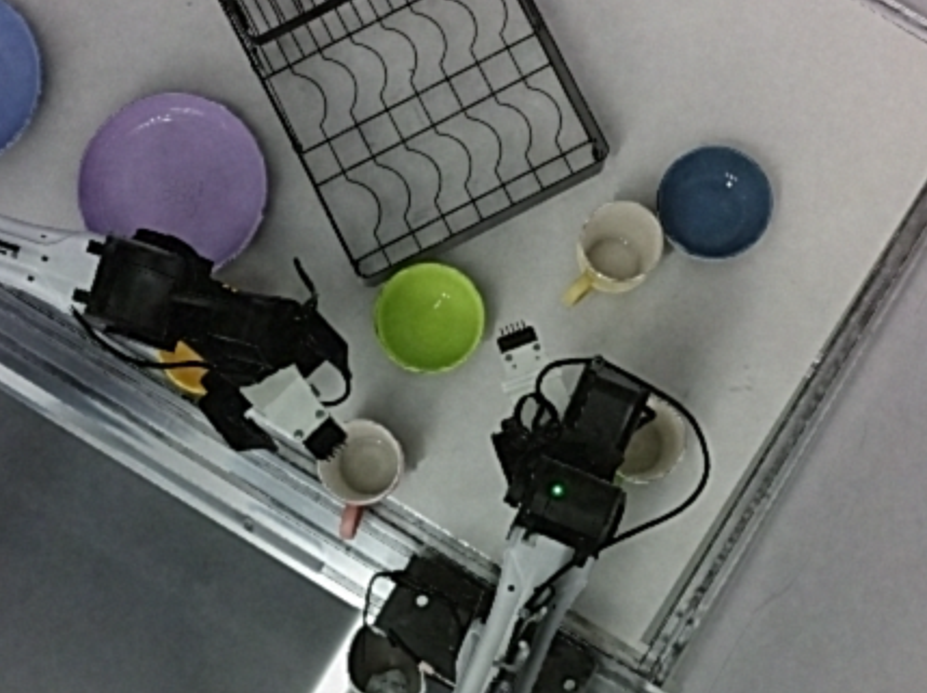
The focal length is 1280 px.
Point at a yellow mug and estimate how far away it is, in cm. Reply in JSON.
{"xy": [603, 251], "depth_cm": 133.1}
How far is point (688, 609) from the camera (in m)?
1.343
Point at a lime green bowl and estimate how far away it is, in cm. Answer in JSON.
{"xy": [433, 303], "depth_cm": 133.1}
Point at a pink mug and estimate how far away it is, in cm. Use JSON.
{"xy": [364, 480], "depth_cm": 132.5}
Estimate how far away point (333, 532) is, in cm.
131.6
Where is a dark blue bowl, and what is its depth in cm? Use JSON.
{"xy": [699, 199], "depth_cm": 133.0}
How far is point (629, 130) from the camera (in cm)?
134.3
